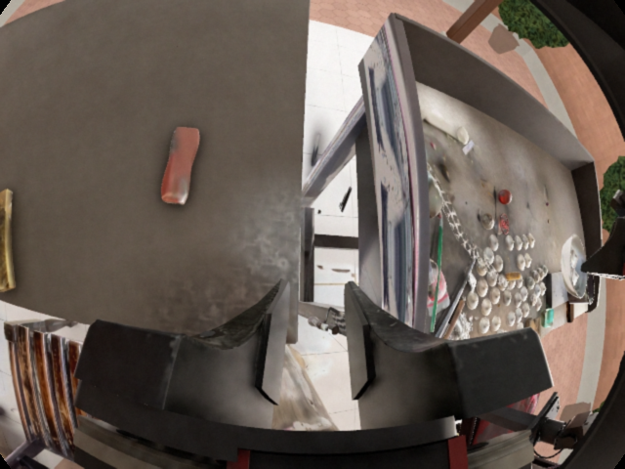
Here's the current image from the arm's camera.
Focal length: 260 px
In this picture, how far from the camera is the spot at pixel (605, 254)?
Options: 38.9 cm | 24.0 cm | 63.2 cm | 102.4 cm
24.0 cm
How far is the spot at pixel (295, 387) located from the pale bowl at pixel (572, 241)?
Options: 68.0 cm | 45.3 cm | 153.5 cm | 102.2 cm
68.0 cm
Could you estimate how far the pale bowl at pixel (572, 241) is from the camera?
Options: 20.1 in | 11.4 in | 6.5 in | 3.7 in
11.4 in
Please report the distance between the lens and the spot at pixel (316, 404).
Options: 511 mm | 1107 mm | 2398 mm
511 mm
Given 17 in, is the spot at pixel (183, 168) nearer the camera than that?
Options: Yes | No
Yes
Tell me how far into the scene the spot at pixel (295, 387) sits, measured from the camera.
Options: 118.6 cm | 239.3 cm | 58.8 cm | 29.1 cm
58.8 cm
